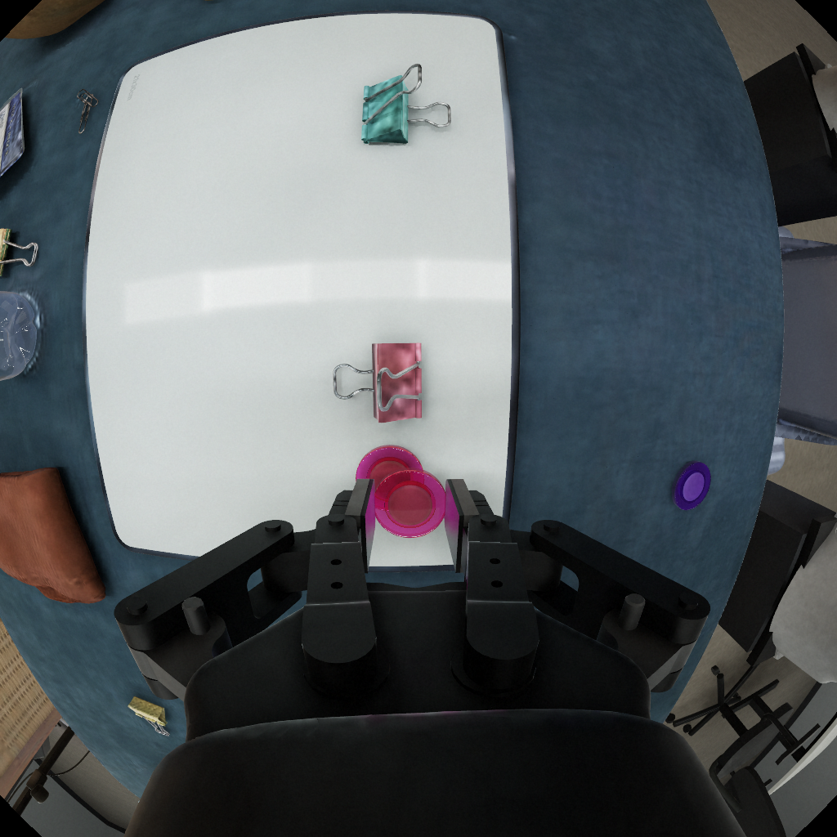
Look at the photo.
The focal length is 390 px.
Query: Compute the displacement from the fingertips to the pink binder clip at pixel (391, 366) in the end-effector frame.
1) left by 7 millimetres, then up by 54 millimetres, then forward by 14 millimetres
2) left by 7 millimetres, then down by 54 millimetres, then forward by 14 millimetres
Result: 1
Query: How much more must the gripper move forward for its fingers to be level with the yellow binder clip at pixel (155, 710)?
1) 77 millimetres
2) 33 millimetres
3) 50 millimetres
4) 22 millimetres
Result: 4
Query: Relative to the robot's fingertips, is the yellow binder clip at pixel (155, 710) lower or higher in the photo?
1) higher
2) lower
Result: 2
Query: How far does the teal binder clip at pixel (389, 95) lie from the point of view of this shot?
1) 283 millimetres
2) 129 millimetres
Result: 2
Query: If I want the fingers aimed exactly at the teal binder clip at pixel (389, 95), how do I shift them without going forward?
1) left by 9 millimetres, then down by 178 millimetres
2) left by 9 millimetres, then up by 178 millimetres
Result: 2
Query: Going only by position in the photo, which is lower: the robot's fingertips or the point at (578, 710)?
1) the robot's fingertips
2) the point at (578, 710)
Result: 2
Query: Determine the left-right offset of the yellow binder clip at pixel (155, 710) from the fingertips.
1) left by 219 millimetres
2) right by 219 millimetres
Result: 1
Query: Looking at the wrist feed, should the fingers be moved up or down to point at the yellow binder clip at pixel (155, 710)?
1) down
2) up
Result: 1
